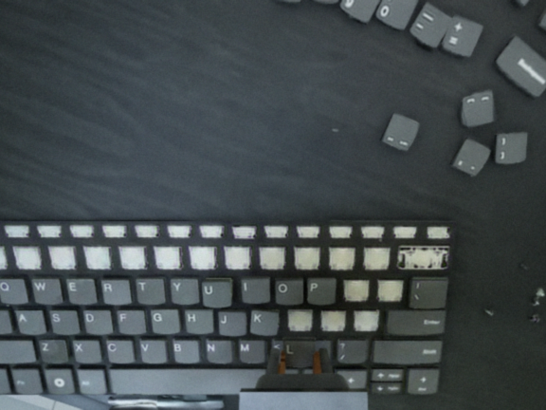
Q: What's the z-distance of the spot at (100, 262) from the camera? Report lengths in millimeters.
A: 180
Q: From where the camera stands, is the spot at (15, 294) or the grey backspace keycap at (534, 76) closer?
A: grey backspace keycap at (534, 76)
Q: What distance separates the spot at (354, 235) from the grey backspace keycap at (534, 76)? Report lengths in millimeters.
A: 116
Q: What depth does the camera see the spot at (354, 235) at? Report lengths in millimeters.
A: 168
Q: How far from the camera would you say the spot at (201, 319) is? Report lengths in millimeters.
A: 181
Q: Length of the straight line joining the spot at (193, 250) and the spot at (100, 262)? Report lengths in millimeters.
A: 52
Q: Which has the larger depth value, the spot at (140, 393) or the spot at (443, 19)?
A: spot at (140, 393)
